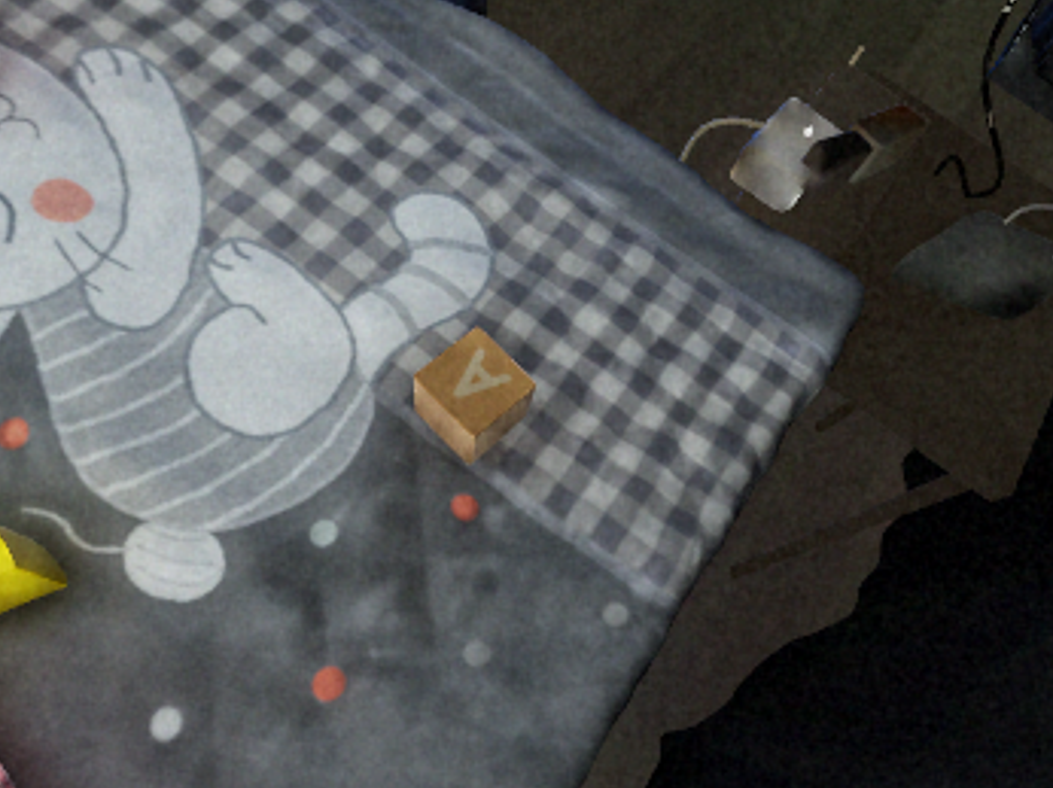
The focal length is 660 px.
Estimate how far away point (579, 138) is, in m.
0.298
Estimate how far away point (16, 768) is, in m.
0.180
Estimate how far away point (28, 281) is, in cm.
22.5
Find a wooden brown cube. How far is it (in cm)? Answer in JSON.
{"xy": [470, 378], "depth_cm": 21.5}
